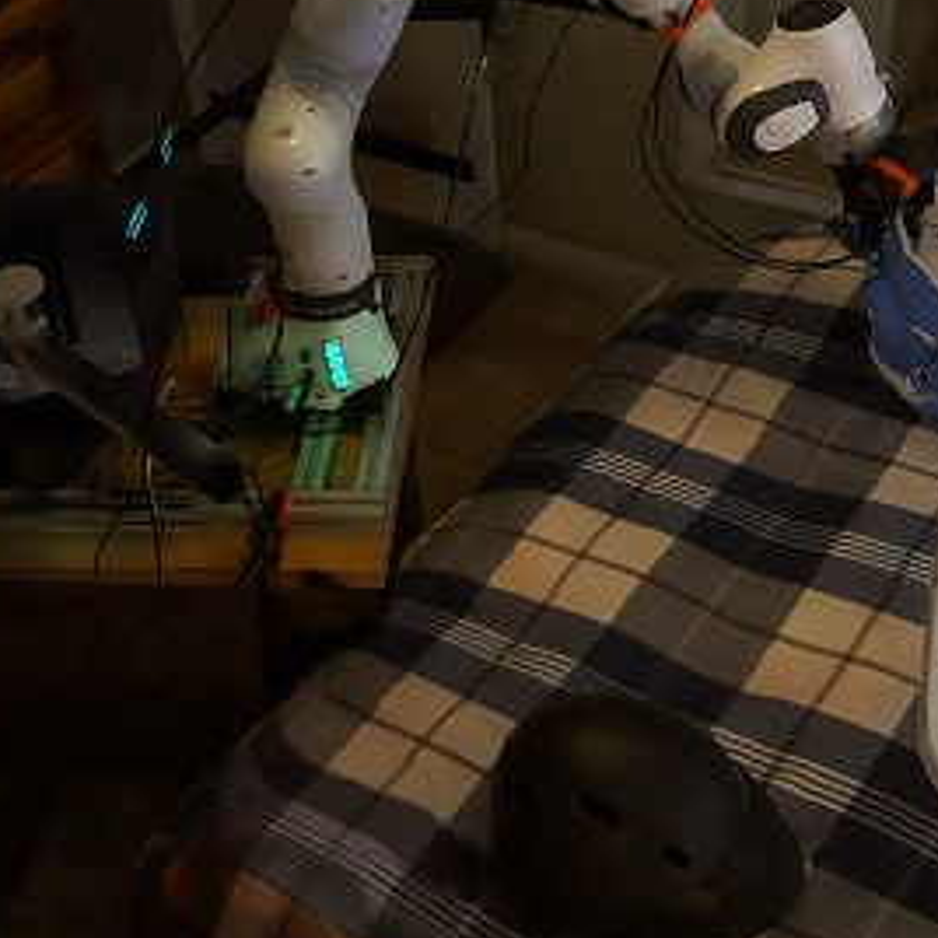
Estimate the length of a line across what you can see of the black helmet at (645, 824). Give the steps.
True size: about 22.3 cm
Opposite edges: (549, 921), (724, 747)
Apparent size = sqrt((724 - 549)^2 + (921 - 747)^2) = 247 px
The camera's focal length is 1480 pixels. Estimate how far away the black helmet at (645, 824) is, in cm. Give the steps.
Depth = focal length * true size / apparent size = 1480 * 22.3 / 247 = 133.6 cm
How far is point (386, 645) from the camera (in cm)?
167.6
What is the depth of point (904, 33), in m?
3.16
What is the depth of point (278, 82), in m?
1.61
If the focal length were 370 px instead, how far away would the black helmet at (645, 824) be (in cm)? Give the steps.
Depth = focal length * true size / apparent size = 370 * 22.3 / 247 = 33.4 cm
